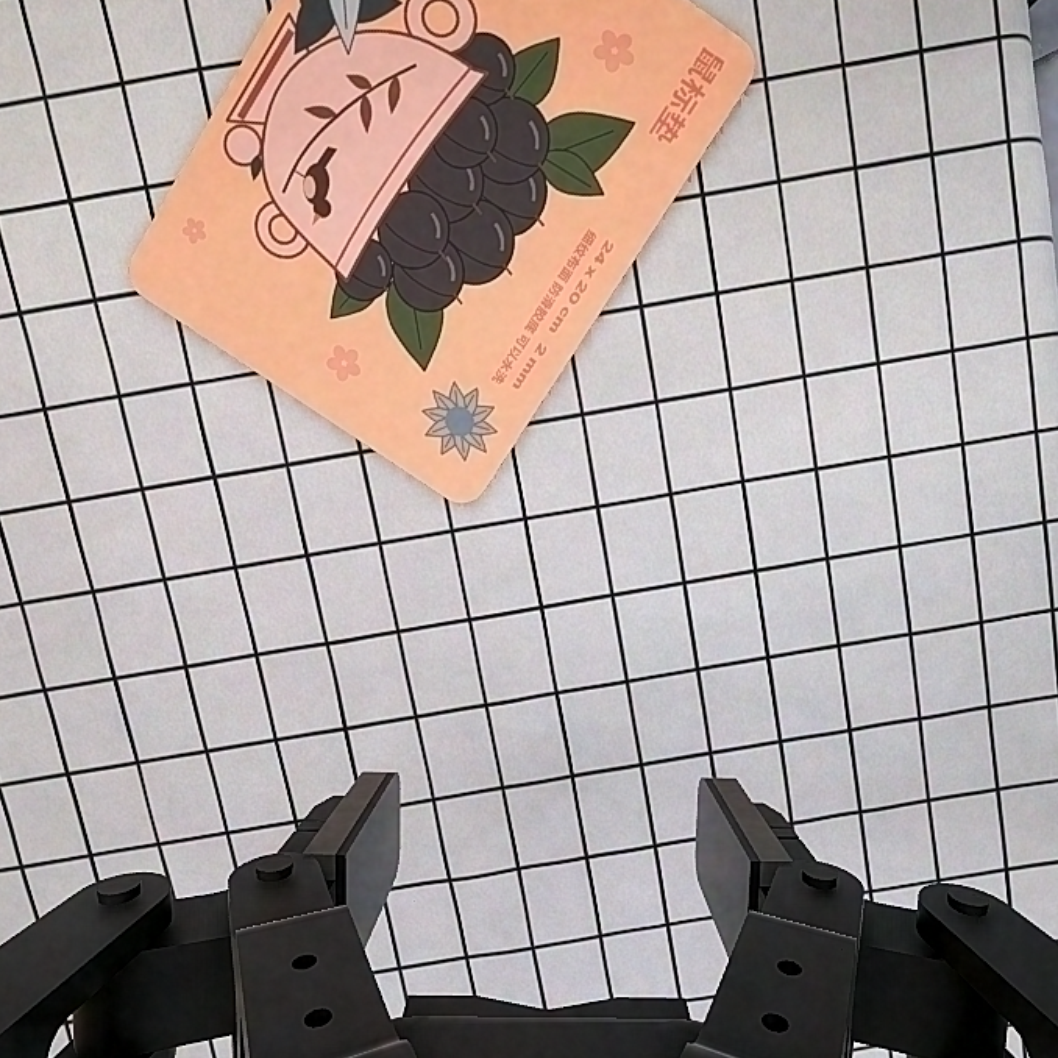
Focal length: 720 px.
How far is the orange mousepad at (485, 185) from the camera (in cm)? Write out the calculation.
Actual size ≈ 20.7 cm
Opposite edges: (256, 36), (623, 275)
Size in pixels = √((623 - 256)² + (275 - 36)²) = 438 px
Distance = focal length × actual size / size in pixels = 720 × 20.7 / 438 = 34.0 cm
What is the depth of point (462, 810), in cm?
39.4
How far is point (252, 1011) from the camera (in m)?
0.067
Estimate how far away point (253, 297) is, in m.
0.357
